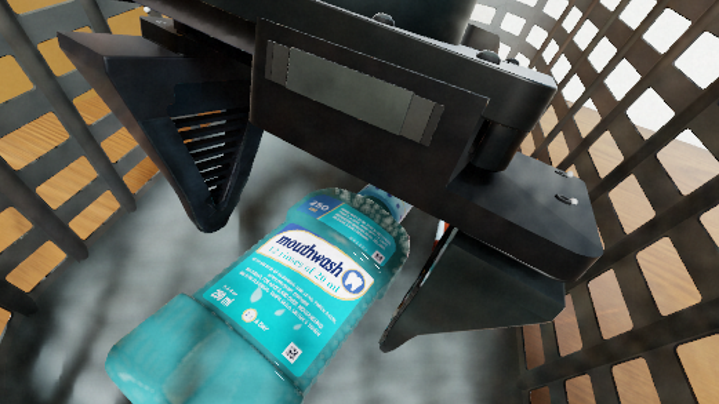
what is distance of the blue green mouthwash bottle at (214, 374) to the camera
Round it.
approximately 11 centimeters
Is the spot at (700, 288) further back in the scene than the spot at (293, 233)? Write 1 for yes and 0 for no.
0
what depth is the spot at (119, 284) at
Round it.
approximately 16 centimeters
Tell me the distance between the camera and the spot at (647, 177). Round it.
approximately 12 centimeters
